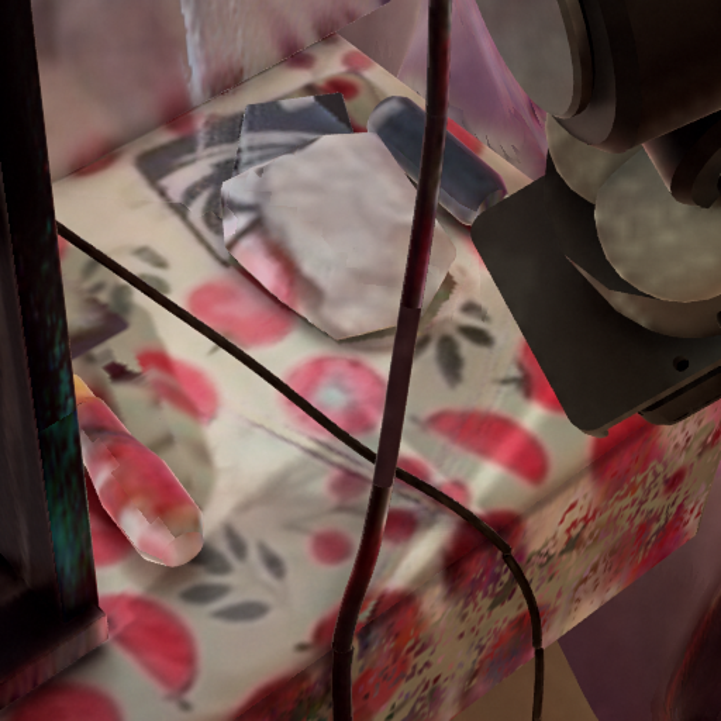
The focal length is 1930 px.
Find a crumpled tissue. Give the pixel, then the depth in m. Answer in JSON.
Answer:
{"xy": [347, 240], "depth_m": 0.658}

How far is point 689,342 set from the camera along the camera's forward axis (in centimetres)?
47.5

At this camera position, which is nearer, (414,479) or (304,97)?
(414,479)

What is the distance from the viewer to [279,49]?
0.756 metres

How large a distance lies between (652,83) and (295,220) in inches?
14.38

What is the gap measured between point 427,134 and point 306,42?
10.02 inches

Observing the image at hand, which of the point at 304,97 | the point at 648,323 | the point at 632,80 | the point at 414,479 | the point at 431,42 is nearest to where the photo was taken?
the point at 632,80

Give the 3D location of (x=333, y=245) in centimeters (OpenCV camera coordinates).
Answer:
(-0.9, -3.9, 65.9)

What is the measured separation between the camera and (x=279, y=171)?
0.675m

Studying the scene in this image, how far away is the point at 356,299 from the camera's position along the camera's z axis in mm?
651

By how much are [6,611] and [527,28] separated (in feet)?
0.994

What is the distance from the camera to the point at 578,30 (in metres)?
0.306

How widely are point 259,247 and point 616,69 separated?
36.8cm

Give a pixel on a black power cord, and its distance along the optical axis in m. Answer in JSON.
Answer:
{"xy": [438, 121], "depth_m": 0.519}

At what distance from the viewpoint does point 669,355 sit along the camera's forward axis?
0.476 meters

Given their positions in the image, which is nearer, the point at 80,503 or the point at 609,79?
the point at 609,79

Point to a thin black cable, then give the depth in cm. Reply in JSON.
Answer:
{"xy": [217, 341], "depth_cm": 58.6}

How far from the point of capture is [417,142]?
70.2cm

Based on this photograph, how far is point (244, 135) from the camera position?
0.723 metres

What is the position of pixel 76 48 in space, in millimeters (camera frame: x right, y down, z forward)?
(-100, -110, 680)
